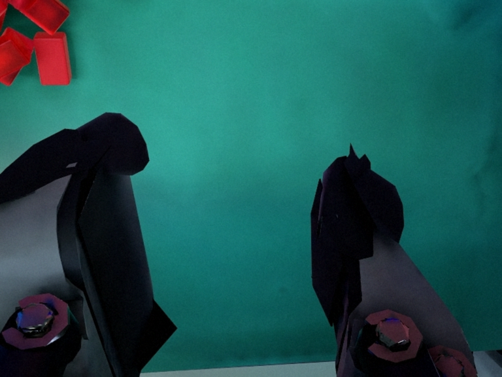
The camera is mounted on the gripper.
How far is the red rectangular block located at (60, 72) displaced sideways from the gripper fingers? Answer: left 7.2 cm
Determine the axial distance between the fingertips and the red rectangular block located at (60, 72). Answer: about 11.1 cm
